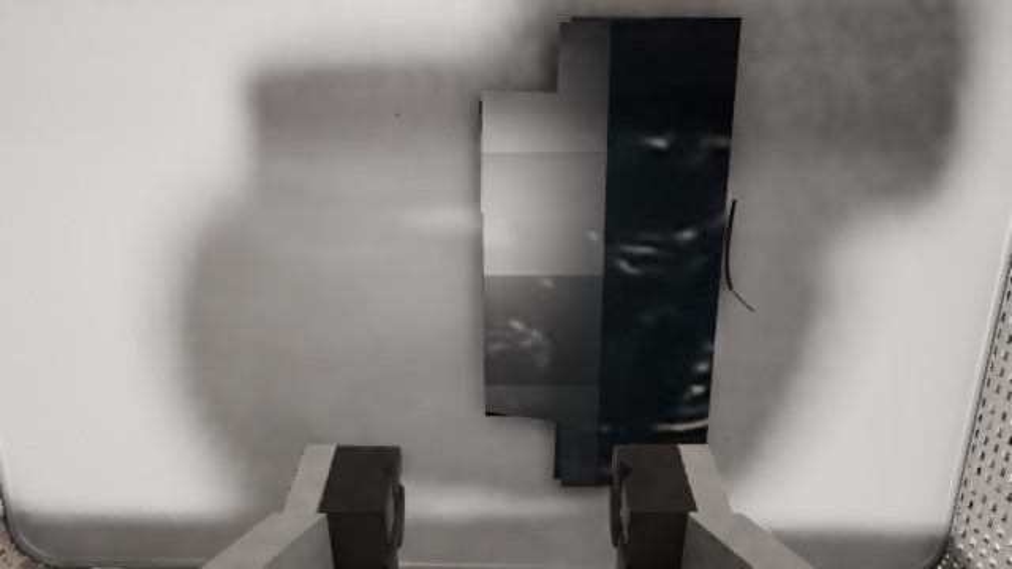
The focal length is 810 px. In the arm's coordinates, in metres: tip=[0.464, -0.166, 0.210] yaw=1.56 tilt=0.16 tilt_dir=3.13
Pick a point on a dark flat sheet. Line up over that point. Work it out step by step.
Dark flat sheet: at (644, 182)
Spot straight below the gripper: (506, 257)
Offset right in the image ≈ 0.042 m
Offset up in the image ≈ 0.023 m
Image right, in the arm's axes = (cos(yaw), sin(yaw)) = (cos(1.56), sin(1.56)) = (0.011, 1.000)
Image up, in the arm's axes = (-sin(yaw), cos(yaw)) = (-1.000, 0.011)
Move = offset right × image right + offset up × image up = 0.042 × (0.011, 1.000) + 0.023 × (-1.000, 0.011) = (-0.023, 0.042) m
Goal = tip + move = (0.464, -0.166) + (-0.023, 0.042) = (0.441, -0.124) m
Distance to move = √((-0.023)² + 0.042²) = 0.048 m
Lined up before the move (within 0.02 m)? 0.048 ≥ 0.02, so no
